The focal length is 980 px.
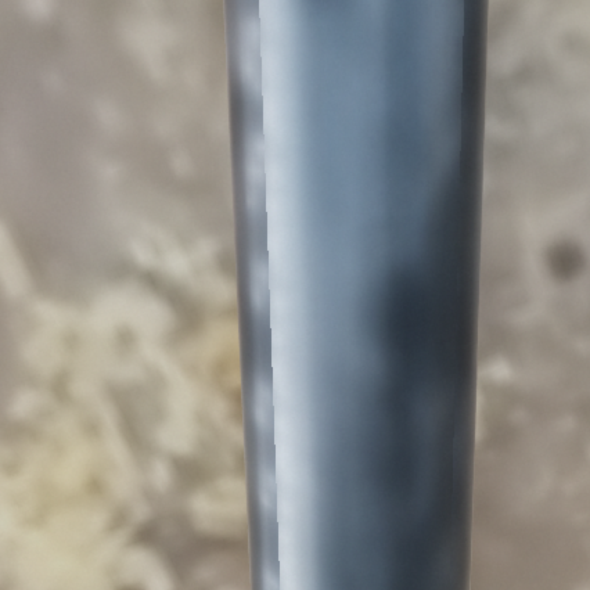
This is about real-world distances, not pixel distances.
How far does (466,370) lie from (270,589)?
2.4 centimetres

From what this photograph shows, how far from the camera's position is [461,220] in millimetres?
69

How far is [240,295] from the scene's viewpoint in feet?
0.243

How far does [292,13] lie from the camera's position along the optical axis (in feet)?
0.208

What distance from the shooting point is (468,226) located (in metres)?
0.070

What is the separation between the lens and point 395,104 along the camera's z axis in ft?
0.210

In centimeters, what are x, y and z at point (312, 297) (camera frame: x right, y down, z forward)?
(0.1, 0.0, 6.8)

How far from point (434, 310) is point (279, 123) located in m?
0.017

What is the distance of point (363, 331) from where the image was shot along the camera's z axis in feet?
0.222

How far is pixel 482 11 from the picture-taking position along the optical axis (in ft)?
0.220

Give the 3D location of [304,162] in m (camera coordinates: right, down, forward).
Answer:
(0.001, -0.009, 0.066)

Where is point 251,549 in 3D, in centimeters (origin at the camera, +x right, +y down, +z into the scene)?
(-0.3, 2.1, 8.0)

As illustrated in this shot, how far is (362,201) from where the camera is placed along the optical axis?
0.065 meters

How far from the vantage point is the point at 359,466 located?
7.0cm
